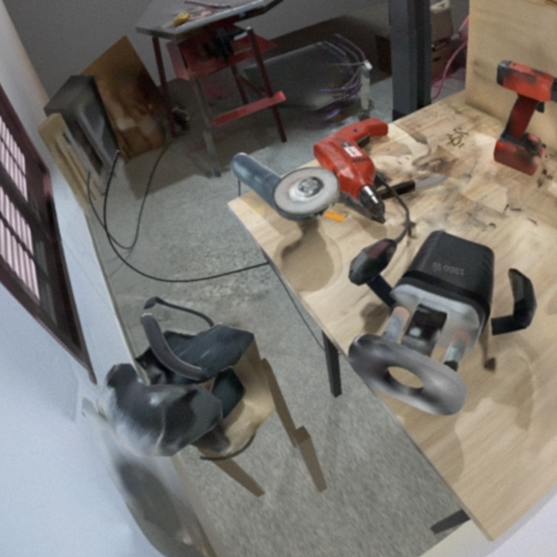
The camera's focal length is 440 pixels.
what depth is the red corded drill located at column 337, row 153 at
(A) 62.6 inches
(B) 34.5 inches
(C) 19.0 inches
(B) 34.5 inches
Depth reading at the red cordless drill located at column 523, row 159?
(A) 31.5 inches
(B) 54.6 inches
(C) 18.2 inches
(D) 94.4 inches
(A) 31.5 inches
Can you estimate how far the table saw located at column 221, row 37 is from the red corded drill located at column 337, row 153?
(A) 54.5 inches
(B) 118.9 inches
(A) 54.5 inches
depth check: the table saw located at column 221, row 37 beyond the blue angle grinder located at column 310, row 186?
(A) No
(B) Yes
(B) Yes
